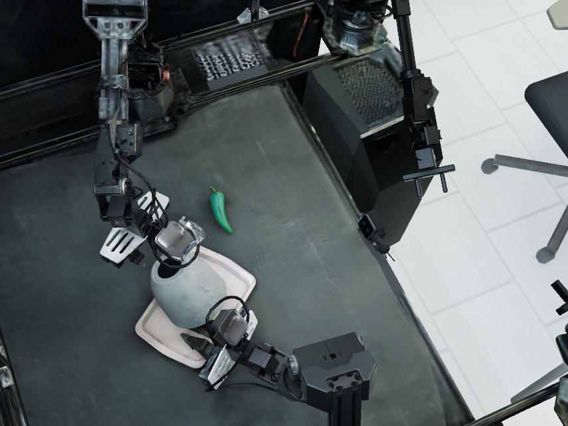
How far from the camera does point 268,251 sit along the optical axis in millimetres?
1482

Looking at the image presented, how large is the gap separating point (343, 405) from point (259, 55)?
99.6 cm

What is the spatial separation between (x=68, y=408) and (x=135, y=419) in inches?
4.79

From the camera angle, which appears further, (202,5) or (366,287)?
(202,5)

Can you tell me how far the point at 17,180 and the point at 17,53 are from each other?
30.0 cm

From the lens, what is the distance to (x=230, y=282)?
144.2 cm

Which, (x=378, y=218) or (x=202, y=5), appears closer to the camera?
(x=378, y=218)

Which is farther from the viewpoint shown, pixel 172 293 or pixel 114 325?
pixel 114 325

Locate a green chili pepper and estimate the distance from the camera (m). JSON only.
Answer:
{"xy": [219, 205], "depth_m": 1.492}

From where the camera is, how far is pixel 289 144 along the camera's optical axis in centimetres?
160.8

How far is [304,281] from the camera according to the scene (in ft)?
4.787

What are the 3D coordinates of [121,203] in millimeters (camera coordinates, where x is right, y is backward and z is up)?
(-265, -1195, 16)

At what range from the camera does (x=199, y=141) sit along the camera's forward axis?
1.591m

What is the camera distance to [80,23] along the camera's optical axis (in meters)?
1.681

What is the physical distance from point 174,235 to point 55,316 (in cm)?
34.1

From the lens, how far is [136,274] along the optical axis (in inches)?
56.46

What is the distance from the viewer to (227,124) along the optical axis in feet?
5.306

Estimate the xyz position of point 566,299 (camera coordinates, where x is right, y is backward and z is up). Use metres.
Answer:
(0.475, -1.254, -0.146)
